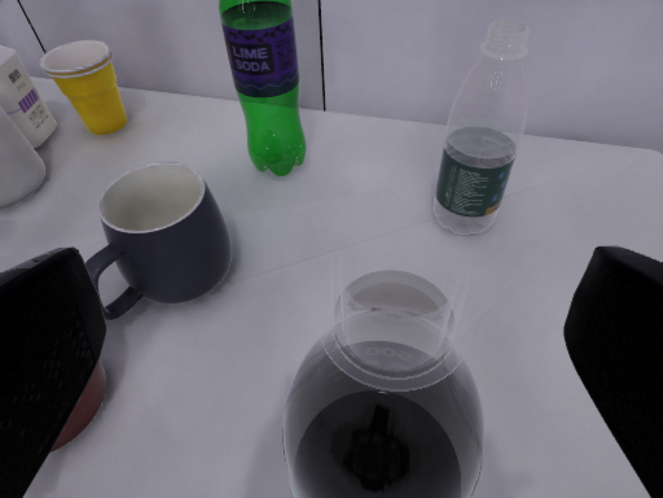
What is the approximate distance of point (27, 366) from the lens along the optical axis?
0.068 meters

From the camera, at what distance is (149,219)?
0.400m

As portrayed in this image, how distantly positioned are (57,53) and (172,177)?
0.282m

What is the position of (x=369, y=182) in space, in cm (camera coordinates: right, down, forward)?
(4.0, -7.0, 47.1)

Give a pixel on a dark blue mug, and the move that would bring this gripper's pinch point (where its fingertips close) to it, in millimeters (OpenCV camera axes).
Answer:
[156, 252], offset (-126, -6, 235)

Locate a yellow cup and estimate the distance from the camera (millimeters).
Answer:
(82,53), 531 millimeters

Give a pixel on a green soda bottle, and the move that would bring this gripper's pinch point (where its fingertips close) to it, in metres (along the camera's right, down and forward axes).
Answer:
(280,131), offset (-0.050, -0.121, 0.349)

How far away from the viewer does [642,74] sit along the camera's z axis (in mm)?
444

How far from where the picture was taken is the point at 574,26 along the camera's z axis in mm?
430

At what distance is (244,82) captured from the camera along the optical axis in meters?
0.398

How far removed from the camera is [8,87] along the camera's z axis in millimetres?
487

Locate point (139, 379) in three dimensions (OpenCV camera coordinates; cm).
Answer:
(-14.2, 9.6, 33.3)

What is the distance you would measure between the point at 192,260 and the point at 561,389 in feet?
0.919

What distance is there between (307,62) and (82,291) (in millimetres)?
505

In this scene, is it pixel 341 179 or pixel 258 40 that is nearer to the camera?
pixel 258 40

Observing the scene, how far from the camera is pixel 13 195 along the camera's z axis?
46.1 centimetres

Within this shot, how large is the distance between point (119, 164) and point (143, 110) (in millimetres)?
112

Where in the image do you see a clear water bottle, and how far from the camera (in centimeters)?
(475, 136), 33.5 centimeters

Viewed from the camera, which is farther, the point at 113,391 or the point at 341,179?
the point at 341,179

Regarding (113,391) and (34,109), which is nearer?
(113,391)

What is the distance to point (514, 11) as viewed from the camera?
43.4 centimetres
